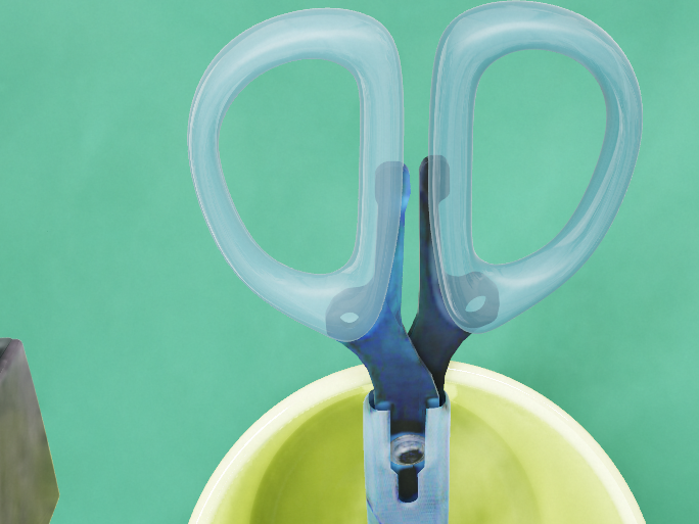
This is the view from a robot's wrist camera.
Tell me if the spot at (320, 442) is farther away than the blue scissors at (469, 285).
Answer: Yep.
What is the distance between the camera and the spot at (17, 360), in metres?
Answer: About 0.076m.
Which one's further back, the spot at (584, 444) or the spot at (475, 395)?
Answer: The spot at (475, 395).
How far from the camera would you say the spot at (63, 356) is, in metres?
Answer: About 0.248m.
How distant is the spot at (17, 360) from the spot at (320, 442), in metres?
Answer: About 0.168m.
